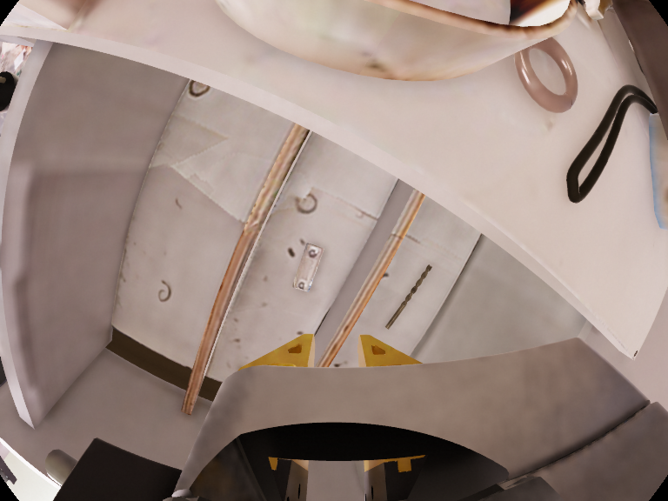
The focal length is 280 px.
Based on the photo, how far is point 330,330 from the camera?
244 mm

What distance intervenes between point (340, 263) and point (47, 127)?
25.5 cm

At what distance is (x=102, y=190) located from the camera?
15.8 centimetres

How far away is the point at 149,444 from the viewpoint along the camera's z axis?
0.18 metres

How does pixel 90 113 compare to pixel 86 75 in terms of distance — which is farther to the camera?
pixel 90 113

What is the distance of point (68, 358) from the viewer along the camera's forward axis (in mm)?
160

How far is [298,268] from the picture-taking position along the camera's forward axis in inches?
10.14

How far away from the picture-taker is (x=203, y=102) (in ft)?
0.69

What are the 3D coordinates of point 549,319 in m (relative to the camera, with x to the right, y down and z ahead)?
(0.162, 0.052, 0.160)

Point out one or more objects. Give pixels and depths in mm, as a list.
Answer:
- silver metal plate (300, 280): 257 mm
- pinkish-brown ring (546, 96): 47 mm

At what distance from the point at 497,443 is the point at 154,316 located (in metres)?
0.32

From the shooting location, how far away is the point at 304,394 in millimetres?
17

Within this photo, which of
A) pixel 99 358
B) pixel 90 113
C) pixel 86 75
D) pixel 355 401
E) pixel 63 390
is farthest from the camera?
pixel 99 358

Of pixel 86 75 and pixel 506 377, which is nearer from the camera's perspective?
pixel 506 377

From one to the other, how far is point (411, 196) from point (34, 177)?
259 mm

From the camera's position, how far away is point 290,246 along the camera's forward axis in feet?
0.83

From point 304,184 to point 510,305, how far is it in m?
0.21

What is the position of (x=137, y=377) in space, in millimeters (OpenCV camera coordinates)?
(-225, 146, 239)
